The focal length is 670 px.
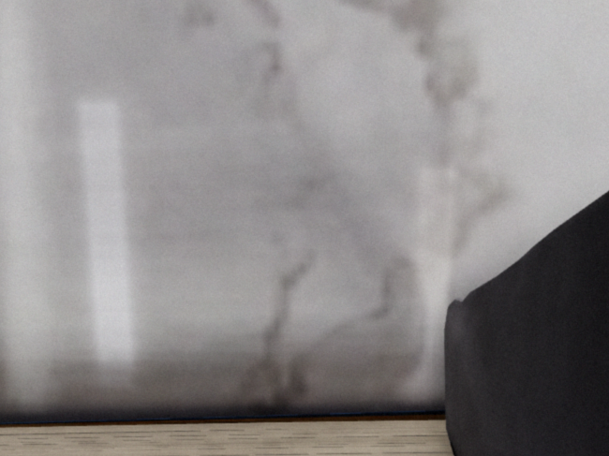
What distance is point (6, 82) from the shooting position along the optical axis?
0.274ft

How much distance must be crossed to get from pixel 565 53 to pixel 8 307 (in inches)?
3.13

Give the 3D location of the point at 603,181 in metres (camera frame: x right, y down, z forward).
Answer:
(0.040, -0.006, 0.089)

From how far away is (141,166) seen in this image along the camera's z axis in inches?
3.40

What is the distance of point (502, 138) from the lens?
0.09 meters

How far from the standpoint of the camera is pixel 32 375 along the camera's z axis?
91 millimetres

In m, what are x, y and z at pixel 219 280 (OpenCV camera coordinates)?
(-0.011, 0.007, 0.090)

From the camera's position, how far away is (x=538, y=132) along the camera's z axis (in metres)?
0.09

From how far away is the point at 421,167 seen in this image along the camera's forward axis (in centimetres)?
8.8

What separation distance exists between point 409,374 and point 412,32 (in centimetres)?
4.6

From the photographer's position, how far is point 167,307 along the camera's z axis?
0.09 m

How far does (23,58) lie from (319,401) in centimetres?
5.9

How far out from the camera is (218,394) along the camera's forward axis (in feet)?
0.31

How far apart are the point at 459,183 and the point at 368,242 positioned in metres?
0.01

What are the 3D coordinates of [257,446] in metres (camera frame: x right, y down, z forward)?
(-0.006, 0.028, 0.085)

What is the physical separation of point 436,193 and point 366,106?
1.5cm

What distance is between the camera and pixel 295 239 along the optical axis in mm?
89

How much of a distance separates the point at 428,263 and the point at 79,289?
0.153 feet
